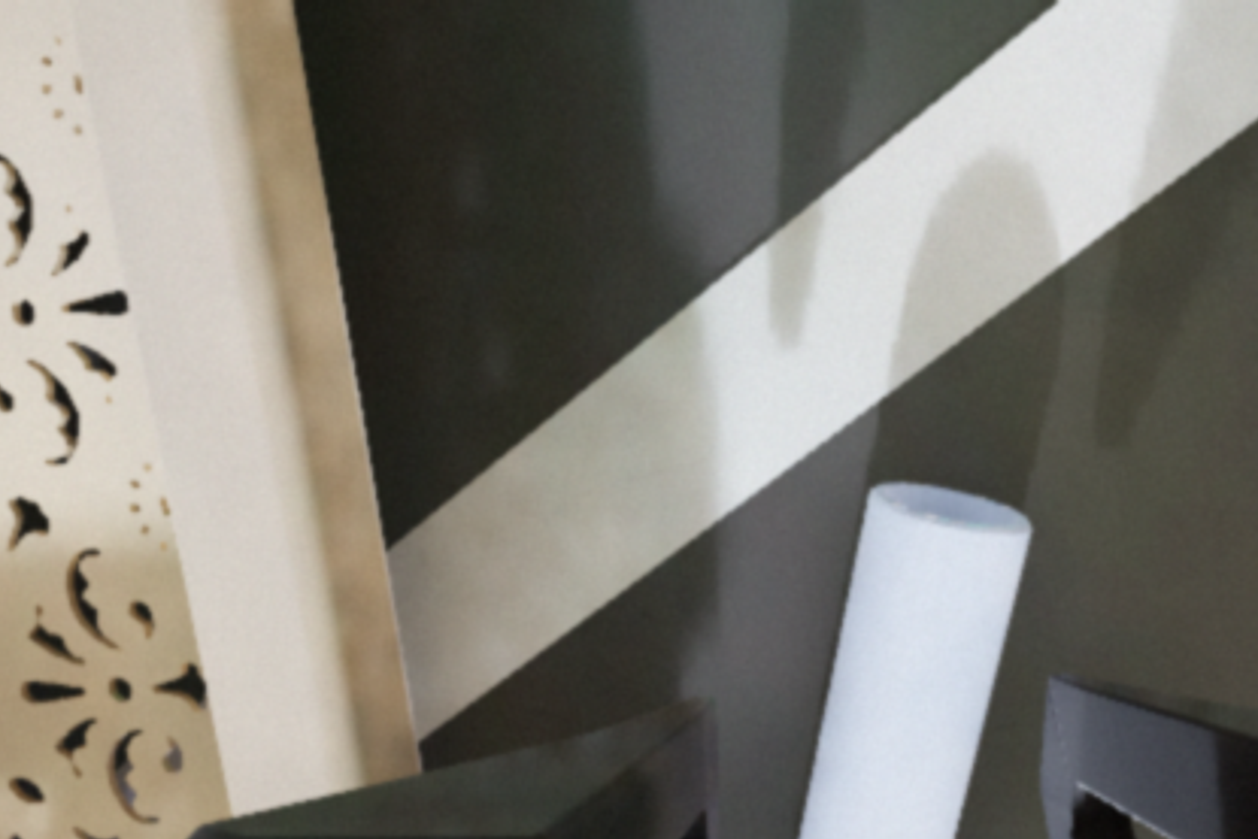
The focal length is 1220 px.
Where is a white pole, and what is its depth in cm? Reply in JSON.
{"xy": [947, 586], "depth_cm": 13.2}
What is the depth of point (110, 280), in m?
0.16
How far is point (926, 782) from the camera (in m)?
0.14
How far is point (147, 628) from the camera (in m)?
0.17
